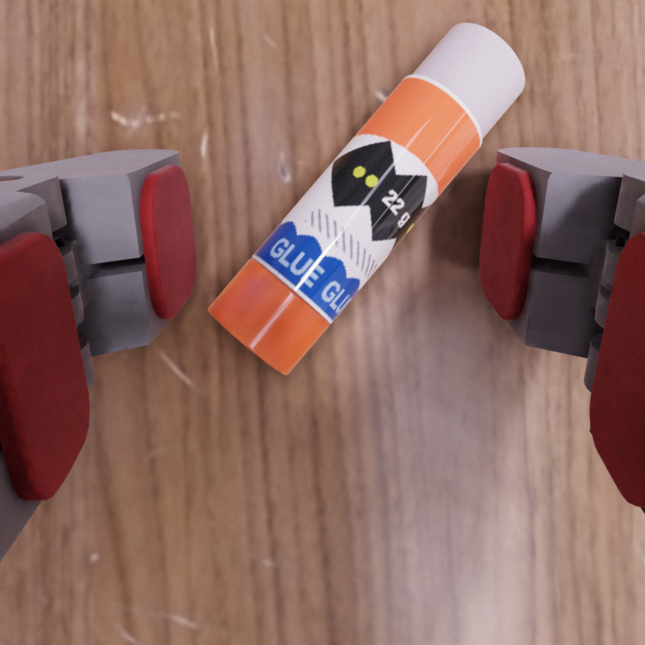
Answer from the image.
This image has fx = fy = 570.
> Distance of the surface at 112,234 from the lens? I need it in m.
0.106 m
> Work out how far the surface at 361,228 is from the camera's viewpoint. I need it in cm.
13.5 cm
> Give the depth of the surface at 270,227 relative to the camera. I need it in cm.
16.3 cm
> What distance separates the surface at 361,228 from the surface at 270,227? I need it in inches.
1.4 in
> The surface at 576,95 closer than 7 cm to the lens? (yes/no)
No
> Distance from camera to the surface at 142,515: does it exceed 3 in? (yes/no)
Yes
